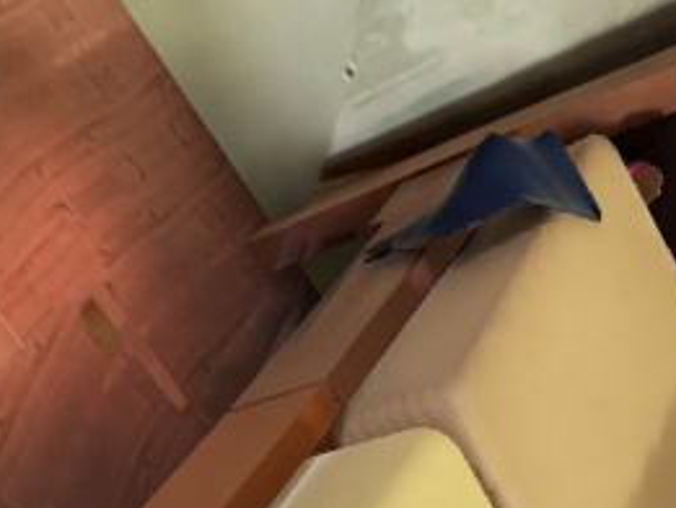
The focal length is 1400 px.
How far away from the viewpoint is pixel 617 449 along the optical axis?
4.483ft

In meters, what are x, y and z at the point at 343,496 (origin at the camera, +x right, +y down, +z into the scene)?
(0.003, 0.185, 1.086)

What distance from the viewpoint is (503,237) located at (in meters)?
1.430

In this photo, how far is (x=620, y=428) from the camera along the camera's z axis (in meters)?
1.384

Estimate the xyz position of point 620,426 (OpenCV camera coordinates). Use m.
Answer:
(0.267, 0.163, 1.386)

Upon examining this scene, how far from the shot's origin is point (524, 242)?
138.1 centimetres

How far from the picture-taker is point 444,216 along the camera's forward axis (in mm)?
1429

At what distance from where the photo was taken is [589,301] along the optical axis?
1.419 metres

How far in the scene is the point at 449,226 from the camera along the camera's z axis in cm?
141.1

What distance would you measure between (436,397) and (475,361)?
54 mm

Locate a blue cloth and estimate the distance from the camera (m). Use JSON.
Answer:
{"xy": [511, 161], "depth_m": 1.412}

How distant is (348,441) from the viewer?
1.231 m
